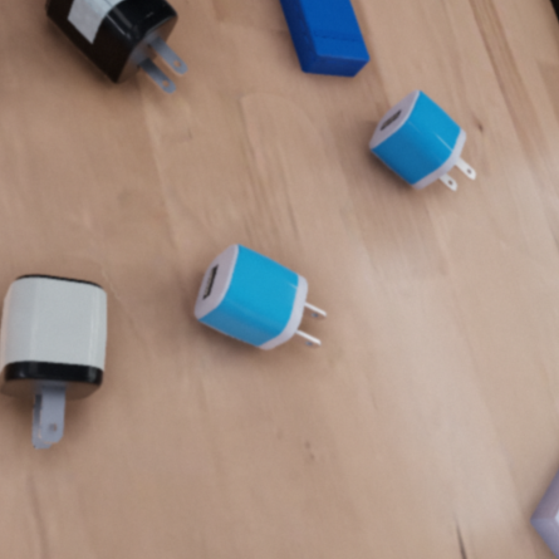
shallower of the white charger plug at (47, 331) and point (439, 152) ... white charger plug at (47, 331)
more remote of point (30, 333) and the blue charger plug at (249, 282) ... blue charger plug at (249, 282)
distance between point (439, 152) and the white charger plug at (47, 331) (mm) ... 201
